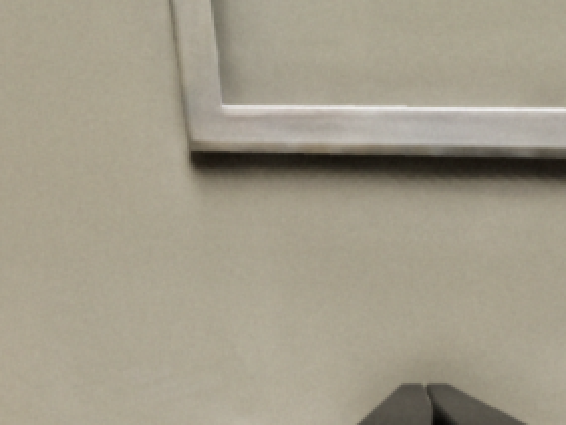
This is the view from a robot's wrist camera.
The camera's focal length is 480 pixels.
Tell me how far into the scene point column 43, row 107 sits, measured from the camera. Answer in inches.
3.4in

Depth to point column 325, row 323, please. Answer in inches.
3.3in

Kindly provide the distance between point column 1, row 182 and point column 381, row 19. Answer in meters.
0.069m

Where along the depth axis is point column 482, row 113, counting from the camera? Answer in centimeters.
6.4cm

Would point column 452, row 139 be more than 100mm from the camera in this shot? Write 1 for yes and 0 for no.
0

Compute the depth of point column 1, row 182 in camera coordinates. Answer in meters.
0.094m

